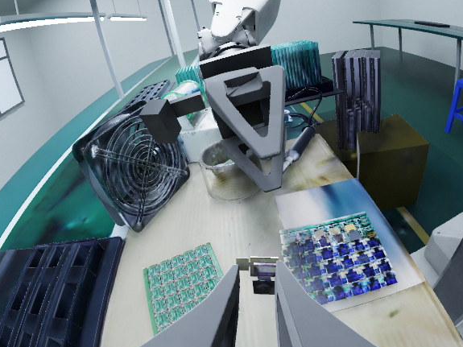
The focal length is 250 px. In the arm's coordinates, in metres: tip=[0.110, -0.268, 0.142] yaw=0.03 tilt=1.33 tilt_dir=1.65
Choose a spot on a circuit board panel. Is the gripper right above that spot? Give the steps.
Circuit board panel: at (289, 239)
Spot straight below the gripper: (289, 346)
Gap right in the image: about 0.009 m
Gap up in the image: about 0.129 m
Image right, in the arm's axes = (cos(yaw), sin(yaw)) = (cos(0.03), sin(0.03)) = (1.000, 0.030)
Image up, in the arm's axes = (-sin(yaw), cos(yaw)) = (-0.030, 1.000)
Move = gap right * image right + gap up * image up = 0.009 * (1.000, 0.030) + 0.129 * (-0.030, 1.000) = (0.005, 0.129) m
Target = tip + move = (0.110, -0.268) + (0.005, 0.129) = (0.115, -0.139) m
Length of the move = sqrt(0.005^2 + 0.129^2) = 0.129 m
Lined up (within 0.02 m)? 0.129 >= 0.02, so no
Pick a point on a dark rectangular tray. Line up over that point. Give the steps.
Dark rectangular tray: at (50, 287)
Spot straight below the gripper: (289, 346)
Gap right in the image: about -0.314 m
Gap up in the image: about 0.025 m
Image right, in the arm's axes = (cos(yaw), sin(yaw)) = (cos(0.03), sin(0.03)) = (1.000, 0.030)
Image up, in the arm's axes = (-sin(yaw), cos(yaw)) = (-0.030, 1.000)
Move = gap right * image right + gap up * image up = -0.314 * (1.000, 0.030) + 0.025 * (-0.030, 1.000) = (-0.315, 0.016) m
Target = tip + move = (0.110, -0.268) + (-0.315, 0.016) = (-0.205, -0.252) m
Length of the move = sqrt((-0.315)^2 + 0.016^2) = 0.315 m
Lined up to begin with (within 0.02 m)? 0.315 >= 0.02, so no
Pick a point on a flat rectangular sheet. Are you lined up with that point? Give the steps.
Flat rectangular sheet: at (335, 197)
Spot straight below the gripper: (289, 346)
Gap right in the image: about 0.079 m
Gap up in the image: about 0.193 m
Image right, in the arm's axes = (cos(yaw), sin(yaw)) = (cos(0.03), sin(0.03)) = (1.000, 0.030)
Image up, in the arm's axes = (-sin(yaw), cos(yaw)) = (-0.030, 1.000)
Move = gap right * image right + gap up * image up = 0.079 * (1.000, 0.030) + 0.193 * (-0.030, 1.000) = (0.073, 0.195) m
Target = tip + move = (0.110, -0.268) + (0.073, 0.195) = (0.183, -0.073) m
Length of the move = sqrt(0.073^2 + 0.195^2) = 0.208 m
Lined up (within 0.02 m)? 0.208 >= 0.02, so no
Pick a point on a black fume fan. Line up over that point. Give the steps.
Black fume fan: at (165, 171)
Spot straight below the gripper: (289, 346)
Gap right in the image: about -0.178 m
Gap up in the image: about 0.250 m
Image right, in the arm's axes = (cos(yaw), sin(yaw)) = (cos(0.03), sin(0.03)) = (1.000, 0.030)
Image up, in the arm's axes = (-sin(yaw), cos(yaw)) = (-0.030, 1.000)
Move = gap right * image right + gap up * image up = -0.178 * (1.000, 0.030) + 0.250 * (-0.030, 1.000) = (-0.185, 0.245) m
Target = tip + move = (0.110, -0.268) + (-0.185, 0.245) = (-0.075, -0.023) m
Length of the move = sqrt((-0.185)^2 + 0.245^2) = 0.307 m
Lined up to begin with (within 0.02 m)? 0.307 >= 0.02, so no
